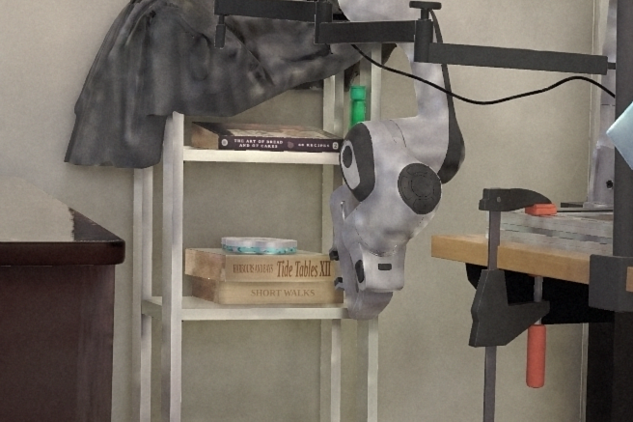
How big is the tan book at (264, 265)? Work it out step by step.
Actual size ≈ 22.8 cm
Edges: (185, 265), (334, 265)
Apparent size = 334 − 185 = 149 px
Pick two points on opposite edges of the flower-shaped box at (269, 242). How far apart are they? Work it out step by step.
Actual size ≈ 11.5 cm
Edges: (221, 242), (296, 242)
Apparent size = 296 − 221 = 75 px
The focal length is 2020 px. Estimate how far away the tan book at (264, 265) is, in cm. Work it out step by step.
Depth = focal length × actual size ÷ apparent size = 2020 × 22.8 ÷ 149 = 309.1 cm
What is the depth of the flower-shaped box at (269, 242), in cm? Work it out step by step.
Depth = focal length × actual size ÷ apparent size = 2020 × 11.5 ÷ 75 = 309.7 cm
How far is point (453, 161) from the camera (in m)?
2.872
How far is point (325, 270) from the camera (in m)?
3.069
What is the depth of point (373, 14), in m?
2.800
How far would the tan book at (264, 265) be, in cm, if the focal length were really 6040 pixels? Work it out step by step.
Depth = focal length × actual size ÷ apparent size = 6040 × 22.8 ÷ 149 = 924.2 cm
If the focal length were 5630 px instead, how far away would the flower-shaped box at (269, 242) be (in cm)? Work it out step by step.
Depth = focal length × actual size ÷ apparent size = 5630 × 11.5 ÷ 75 = 863.3 cm
